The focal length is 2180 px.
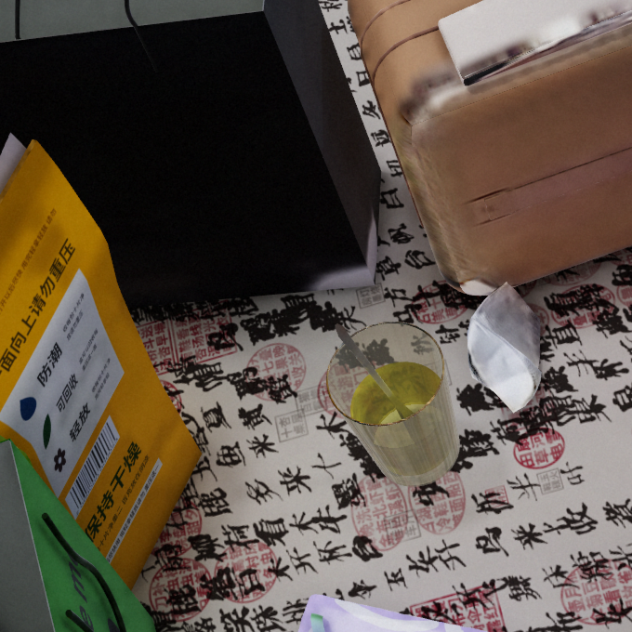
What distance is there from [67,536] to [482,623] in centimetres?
28.4

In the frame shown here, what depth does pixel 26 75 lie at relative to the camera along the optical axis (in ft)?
4.569

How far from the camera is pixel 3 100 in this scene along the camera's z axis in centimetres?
141.6

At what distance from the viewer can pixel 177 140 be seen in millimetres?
1443

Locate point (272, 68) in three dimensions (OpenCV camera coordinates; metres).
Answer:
(-0.027, -0.156, 1.372)

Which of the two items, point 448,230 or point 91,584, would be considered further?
point 448,230

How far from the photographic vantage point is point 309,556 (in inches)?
57.91

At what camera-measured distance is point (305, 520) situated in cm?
148.7

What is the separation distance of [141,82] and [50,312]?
0.167 meters

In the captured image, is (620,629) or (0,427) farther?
(620,629)

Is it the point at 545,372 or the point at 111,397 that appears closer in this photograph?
the point at 111,397

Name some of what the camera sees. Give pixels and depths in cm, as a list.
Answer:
- white flat box (534,9): 136.3 cm
- crumpled white tissue (503,326): 151.3 cm
- grey utensil (345,339): 142.5 cm

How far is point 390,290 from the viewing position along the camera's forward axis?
61.86 inches

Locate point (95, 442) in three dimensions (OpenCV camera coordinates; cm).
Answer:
(-14.2, 8.2, 140.0)

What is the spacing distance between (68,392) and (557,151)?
352mm

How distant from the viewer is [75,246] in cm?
134.7

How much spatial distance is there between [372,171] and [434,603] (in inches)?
13.48

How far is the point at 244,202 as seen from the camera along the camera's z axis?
1498 mm
